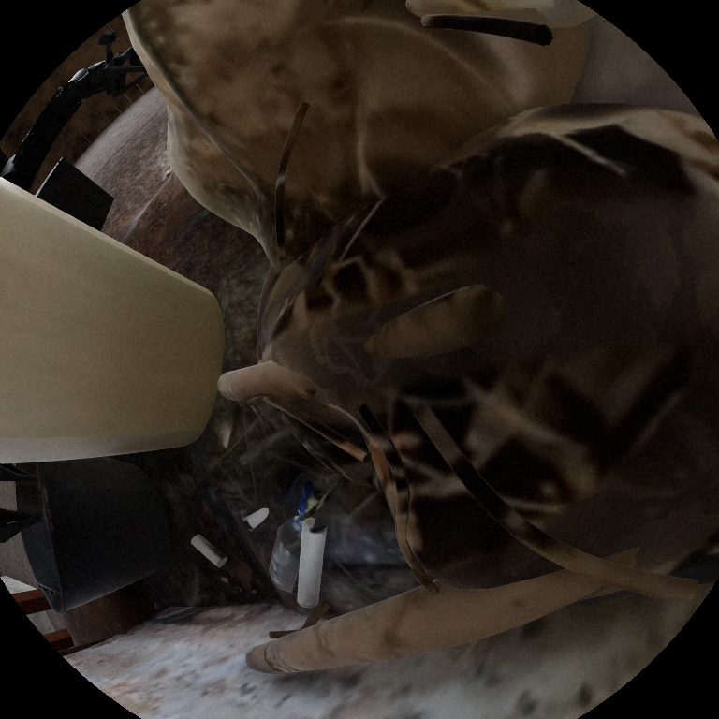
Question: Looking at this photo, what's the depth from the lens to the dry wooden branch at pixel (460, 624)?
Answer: 2.1in.

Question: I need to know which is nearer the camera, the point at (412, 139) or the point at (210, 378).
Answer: The point at (412, 139).

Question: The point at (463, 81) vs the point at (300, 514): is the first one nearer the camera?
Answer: Yes.

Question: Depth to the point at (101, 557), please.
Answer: 6.5in.

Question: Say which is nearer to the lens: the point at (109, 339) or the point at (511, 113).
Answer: The point at (511, 113).

